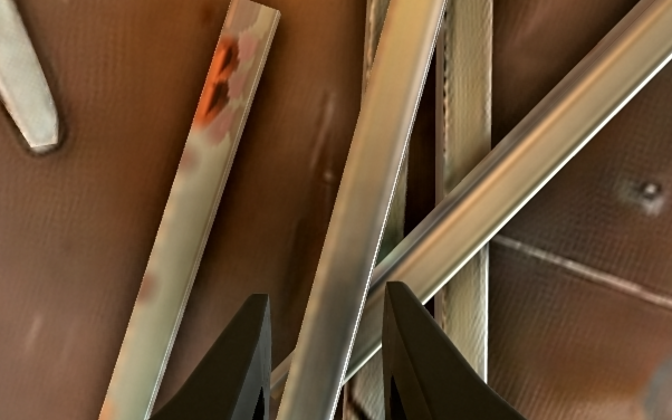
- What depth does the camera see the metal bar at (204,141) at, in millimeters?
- 167 millimeters
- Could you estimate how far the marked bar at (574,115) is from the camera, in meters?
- 0.158 meters
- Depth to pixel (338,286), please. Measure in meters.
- 0.152 meters
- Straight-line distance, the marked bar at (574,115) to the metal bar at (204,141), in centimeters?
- 8.8 centimeters
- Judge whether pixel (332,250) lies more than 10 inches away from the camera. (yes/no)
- No
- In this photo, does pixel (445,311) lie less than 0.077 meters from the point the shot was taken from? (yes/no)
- No
